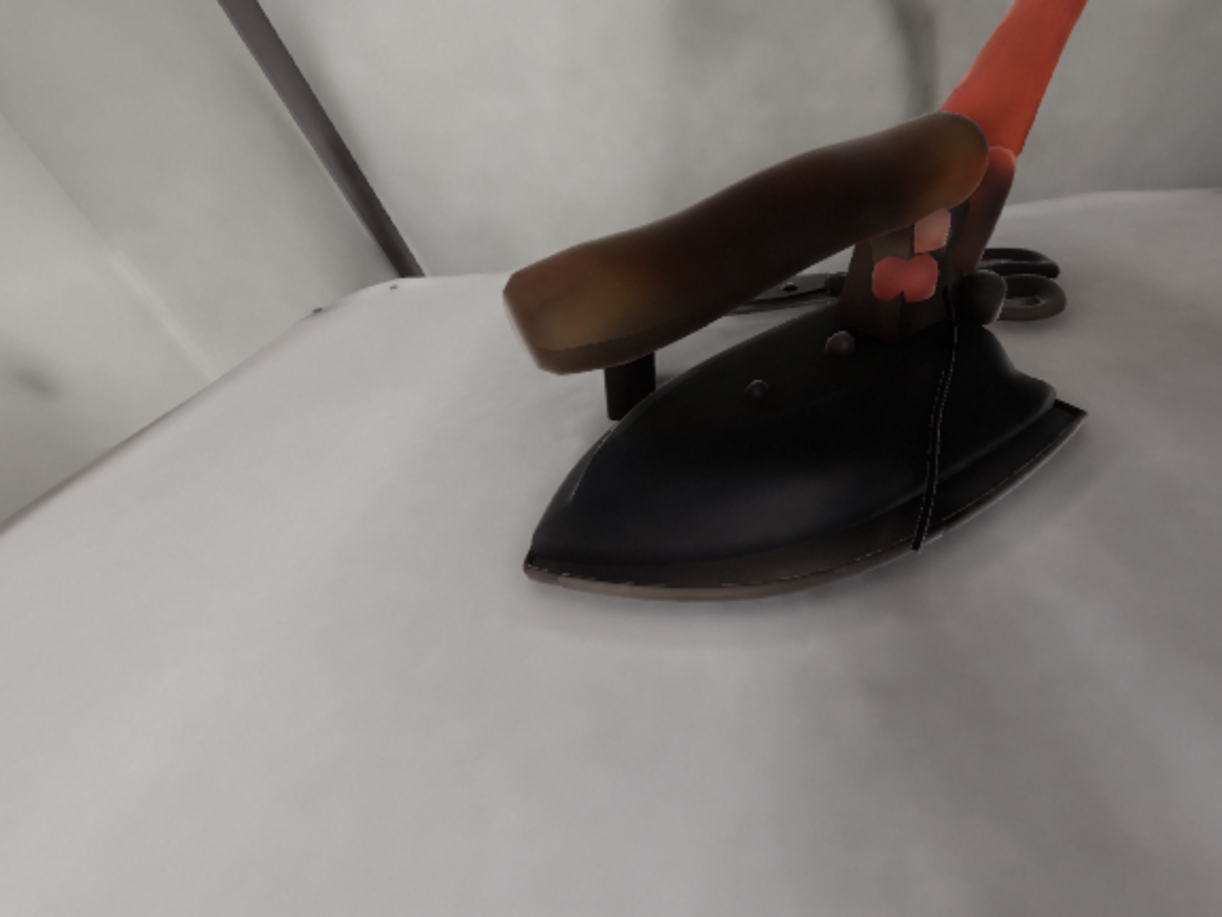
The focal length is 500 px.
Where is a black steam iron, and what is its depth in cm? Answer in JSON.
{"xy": [762, 438], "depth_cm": 16.7}
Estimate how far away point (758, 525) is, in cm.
16.1
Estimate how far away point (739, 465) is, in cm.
16.6
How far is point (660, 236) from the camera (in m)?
0.132
